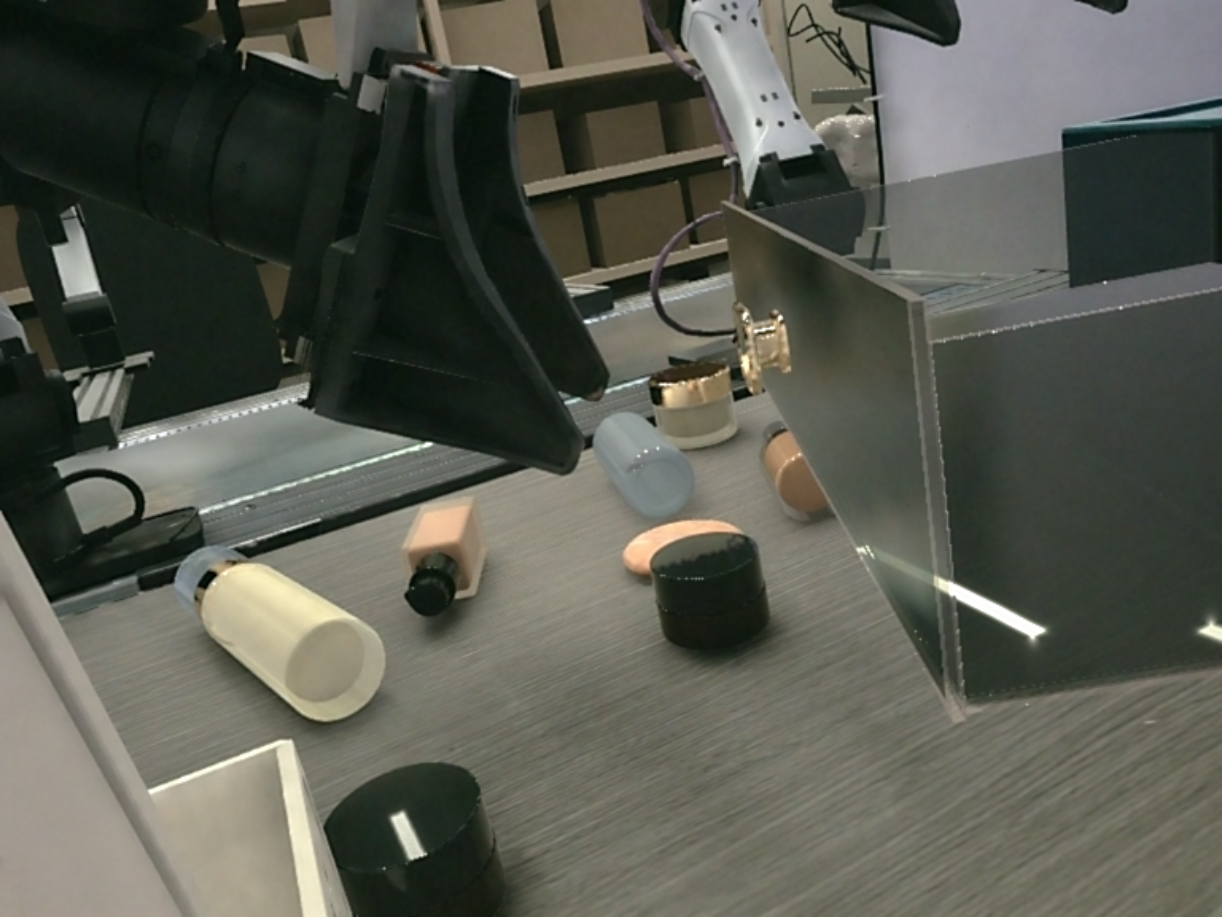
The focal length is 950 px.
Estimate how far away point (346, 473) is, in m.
0.74
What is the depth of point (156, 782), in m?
0.37
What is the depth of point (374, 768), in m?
0.35
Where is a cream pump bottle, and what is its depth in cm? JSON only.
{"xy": [344, 658], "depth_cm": 38.0}
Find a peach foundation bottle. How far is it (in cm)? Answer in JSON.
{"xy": [443, 519], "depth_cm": 49.4}
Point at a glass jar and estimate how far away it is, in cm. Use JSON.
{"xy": [694, 419], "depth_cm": 62.4}
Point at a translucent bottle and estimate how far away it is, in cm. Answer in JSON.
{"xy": [657, 470], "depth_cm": 51.7}
